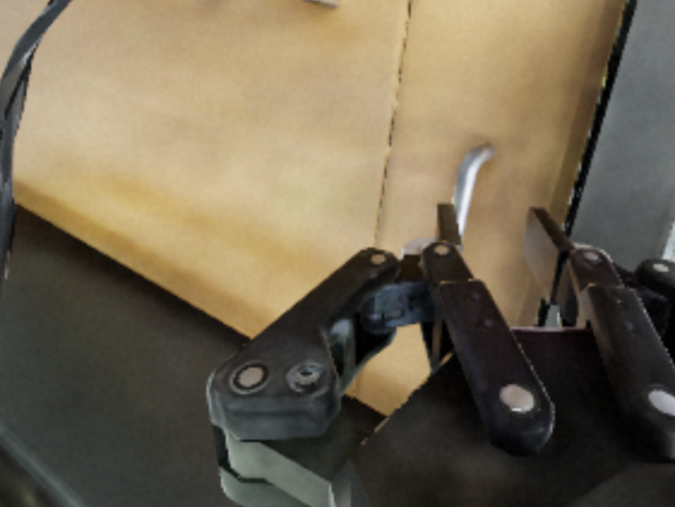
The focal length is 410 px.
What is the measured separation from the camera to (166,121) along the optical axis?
0.391 metres

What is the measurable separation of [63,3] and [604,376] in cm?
11.7

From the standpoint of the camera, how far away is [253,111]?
323mm

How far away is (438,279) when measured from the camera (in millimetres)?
108

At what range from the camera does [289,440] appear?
8.4cm

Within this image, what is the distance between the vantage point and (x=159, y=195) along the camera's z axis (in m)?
0.433

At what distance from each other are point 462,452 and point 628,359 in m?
0.036

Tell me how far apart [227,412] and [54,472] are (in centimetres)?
29.4

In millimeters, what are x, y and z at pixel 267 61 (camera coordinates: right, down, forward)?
(-48, -143, 298)

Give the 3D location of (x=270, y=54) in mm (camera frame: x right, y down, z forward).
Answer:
(-46, -147, 294)

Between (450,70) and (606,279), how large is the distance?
0.527ft

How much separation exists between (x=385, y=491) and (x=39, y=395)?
0.375 metres

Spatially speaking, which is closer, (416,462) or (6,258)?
(416,462)

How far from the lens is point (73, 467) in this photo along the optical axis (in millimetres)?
324

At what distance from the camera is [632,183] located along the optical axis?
0.491 ft

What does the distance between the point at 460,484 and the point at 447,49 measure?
0.214 metres

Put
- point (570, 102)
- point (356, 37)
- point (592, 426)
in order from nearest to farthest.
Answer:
1. point (592, 426)
2. point (570, 102)
3. point (356, 37)

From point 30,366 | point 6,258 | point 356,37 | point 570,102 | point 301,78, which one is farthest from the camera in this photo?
point 30,366

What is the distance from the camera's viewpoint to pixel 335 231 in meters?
0.311

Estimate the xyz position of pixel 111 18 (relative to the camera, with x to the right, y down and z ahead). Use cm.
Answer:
(-19.7, -21.8, 39.4)

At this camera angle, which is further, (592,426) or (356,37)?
(356,37)

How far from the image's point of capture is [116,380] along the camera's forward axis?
387 mm
